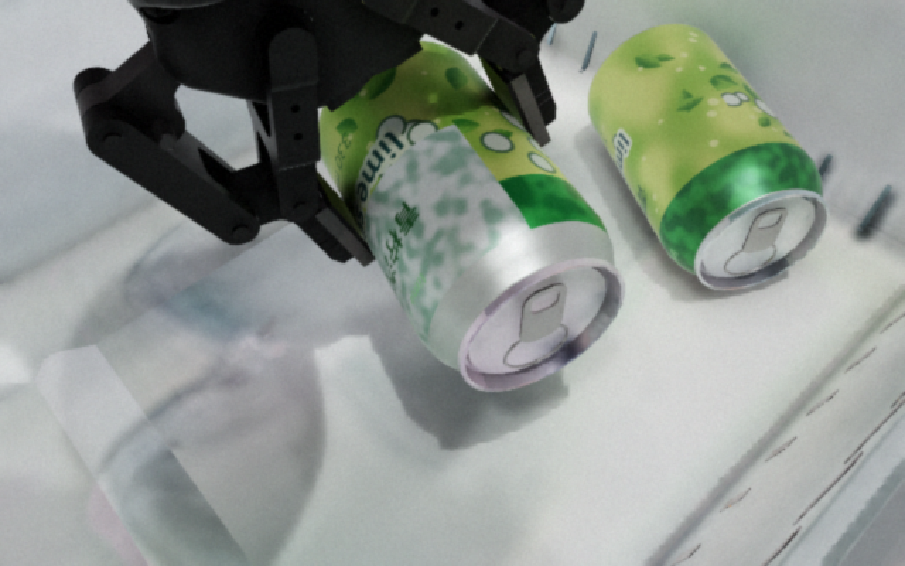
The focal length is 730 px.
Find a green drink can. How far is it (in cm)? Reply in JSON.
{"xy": [474, 292], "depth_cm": 19.6}
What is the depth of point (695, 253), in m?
0.288
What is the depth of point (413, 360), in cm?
30.2
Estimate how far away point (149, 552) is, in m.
0.256
